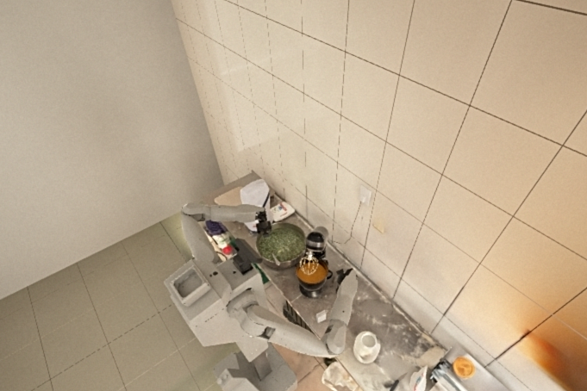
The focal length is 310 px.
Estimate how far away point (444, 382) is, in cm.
171.7
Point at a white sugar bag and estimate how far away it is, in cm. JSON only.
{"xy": [419, 379], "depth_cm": 177.9}
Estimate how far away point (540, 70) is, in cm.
91.9
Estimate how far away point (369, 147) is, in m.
1.661
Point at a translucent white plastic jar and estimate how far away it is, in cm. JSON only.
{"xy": [368, 352], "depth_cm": 186.1}
